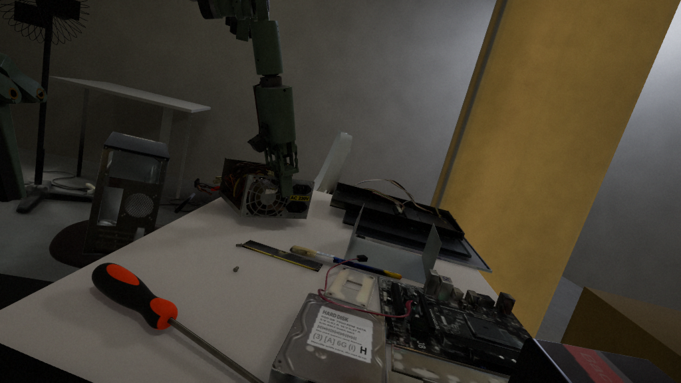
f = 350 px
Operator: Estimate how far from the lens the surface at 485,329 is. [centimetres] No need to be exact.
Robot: about 48 centimetres
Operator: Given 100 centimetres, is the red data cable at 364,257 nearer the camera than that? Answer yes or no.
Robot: yes
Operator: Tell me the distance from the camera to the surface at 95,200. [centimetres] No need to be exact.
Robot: about 103 centimetres
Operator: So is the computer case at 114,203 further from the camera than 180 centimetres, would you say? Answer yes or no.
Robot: no
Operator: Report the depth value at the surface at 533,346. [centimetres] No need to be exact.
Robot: about 21 centimetres
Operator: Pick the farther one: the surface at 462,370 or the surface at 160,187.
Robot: the surface at 160,187
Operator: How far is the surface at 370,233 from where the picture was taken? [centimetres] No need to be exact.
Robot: about 80 centimetres
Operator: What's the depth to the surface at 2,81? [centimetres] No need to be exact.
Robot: about 18 centimetres
